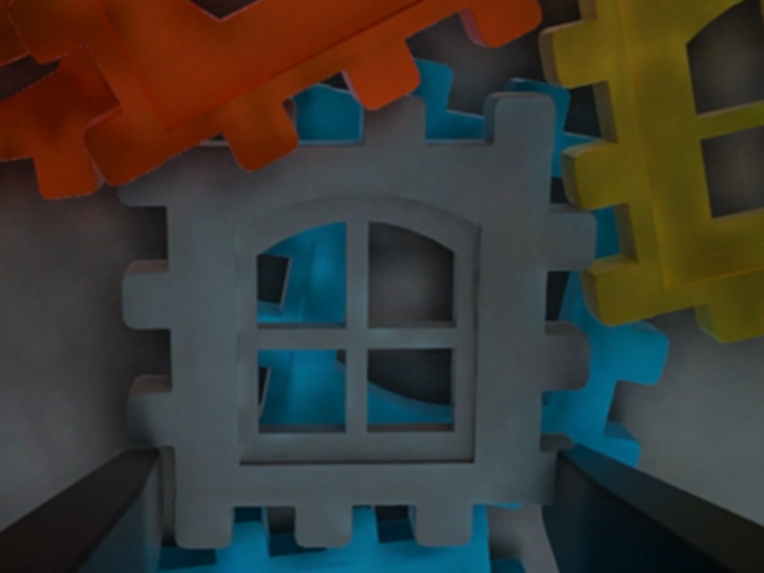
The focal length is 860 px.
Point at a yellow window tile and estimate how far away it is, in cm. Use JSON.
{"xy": [659, 2], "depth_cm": 9.6}
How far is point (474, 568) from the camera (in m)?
0.11
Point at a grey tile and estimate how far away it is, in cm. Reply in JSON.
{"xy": [228, 446], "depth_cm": 10.1}
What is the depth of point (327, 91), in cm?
10.2
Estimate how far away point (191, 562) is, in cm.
11.2
